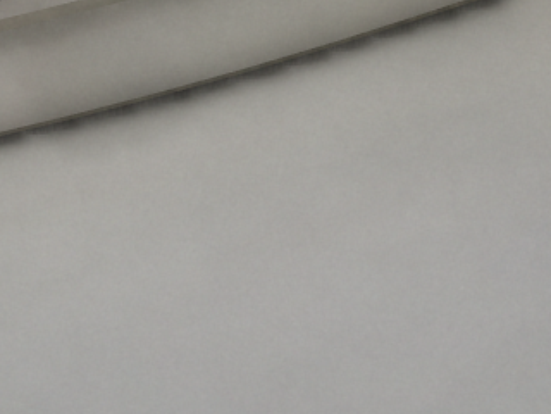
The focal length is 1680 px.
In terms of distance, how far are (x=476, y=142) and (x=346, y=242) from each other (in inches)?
1.06

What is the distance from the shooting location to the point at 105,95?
248 mm

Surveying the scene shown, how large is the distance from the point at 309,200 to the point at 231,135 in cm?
2.7

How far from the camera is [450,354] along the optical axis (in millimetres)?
172

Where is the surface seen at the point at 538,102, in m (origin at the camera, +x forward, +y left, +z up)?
(0.222, -0.035, 0.014)

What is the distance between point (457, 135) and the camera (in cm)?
21.8

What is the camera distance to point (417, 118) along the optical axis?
0.740ft

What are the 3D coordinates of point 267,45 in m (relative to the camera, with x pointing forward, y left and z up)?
(0.249, 0.001, 0.024)

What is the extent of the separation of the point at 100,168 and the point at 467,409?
8.6 cm

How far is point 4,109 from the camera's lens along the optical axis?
0.247 meters

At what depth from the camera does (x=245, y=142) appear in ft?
0.757

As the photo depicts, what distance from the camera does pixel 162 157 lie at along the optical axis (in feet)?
0.761

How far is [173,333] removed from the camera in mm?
188

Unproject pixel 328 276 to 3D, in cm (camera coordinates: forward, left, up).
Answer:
(19.2, -0.6, -0.8)

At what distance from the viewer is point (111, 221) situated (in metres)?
0.217
